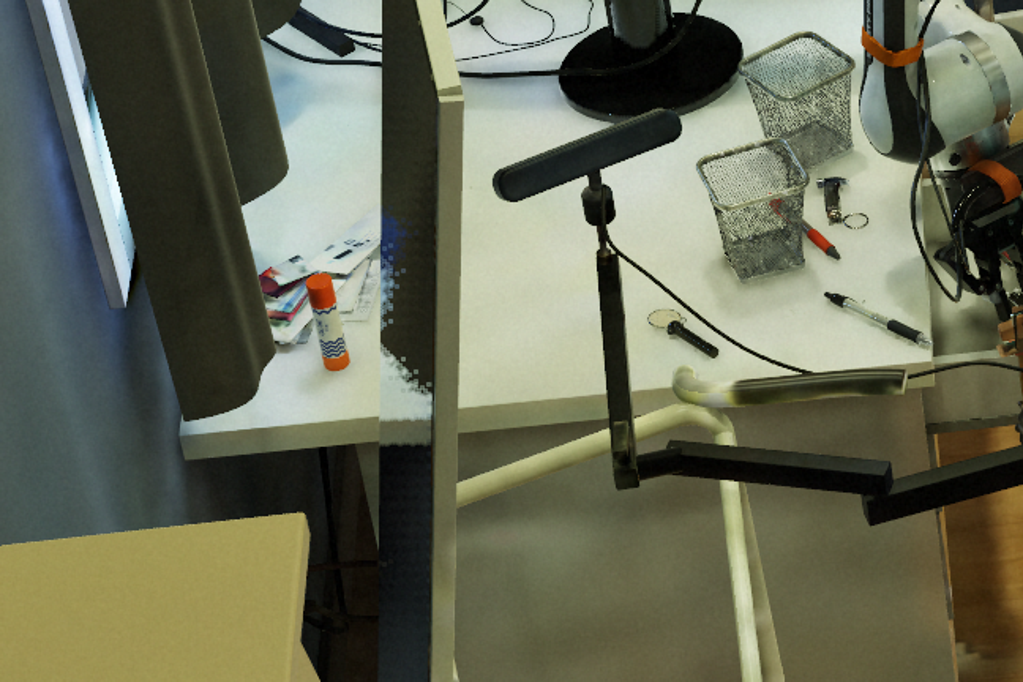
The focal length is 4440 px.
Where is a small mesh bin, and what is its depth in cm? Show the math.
Position in the image: (768, 245)
Edges: (742, 145), (787, 273)
Span in pixels = √((787 - 742)² + (273 - 145)²) = 136 px
Physical span ≈ 13.6 cm
Depth = focal length × physical span / span in pixels = 4440 × 13.6 / 136 = 444.0 cm
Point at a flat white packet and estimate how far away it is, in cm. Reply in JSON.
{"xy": [362, 308], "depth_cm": 451.0}
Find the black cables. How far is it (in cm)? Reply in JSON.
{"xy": [318, 30], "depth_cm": 492.1}
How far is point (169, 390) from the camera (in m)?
4.396
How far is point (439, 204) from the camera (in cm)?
325.2
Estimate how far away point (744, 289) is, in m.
4.446
